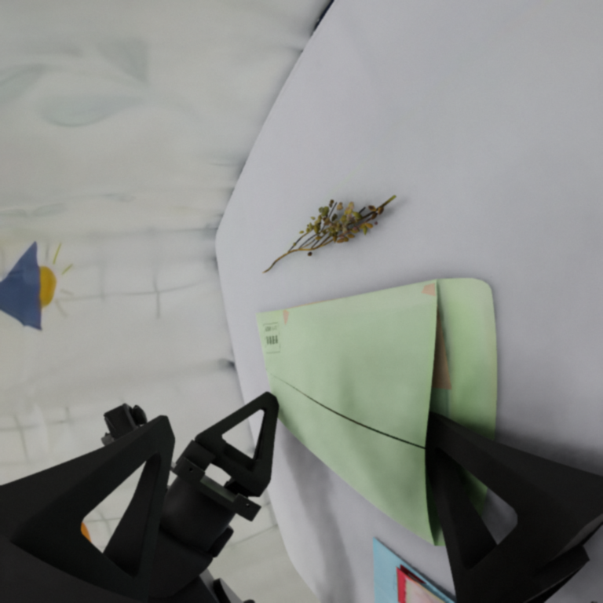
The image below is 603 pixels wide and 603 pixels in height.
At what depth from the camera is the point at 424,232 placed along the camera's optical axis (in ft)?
0.326

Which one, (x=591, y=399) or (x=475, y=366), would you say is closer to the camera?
(x=591, y=399)

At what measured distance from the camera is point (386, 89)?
0.098 metres

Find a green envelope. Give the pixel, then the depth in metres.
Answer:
(384,363), 0.112 metres

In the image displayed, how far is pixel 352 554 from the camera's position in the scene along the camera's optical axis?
185 millimetres

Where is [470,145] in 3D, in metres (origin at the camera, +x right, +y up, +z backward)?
(0.052, 0.048, -0.074)

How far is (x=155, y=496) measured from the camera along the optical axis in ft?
0.266

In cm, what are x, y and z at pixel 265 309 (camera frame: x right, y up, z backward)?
(-3.2, -0.7, -27.3)

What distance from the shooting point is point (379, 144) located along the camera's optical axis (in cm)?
11.0

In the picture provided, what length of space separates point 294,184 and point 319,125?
0.150ft

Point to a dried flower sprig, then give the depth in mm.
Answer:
[335,227], 134 mm

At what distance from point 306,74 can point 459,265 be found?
0.481 feet

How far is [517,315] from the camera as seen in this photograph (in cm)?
7.1

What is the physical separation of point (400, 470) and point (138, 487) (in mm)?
98

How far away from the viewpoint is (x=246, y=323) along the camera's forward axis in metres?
0.343

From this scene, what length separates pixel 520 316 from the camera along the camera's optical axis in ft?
0.229

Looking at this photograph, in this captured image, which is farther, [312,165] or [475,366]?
[312,165]

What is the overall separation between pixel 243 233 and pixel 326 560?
0.367m

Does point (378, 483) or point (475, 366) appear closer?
point (475, 366)
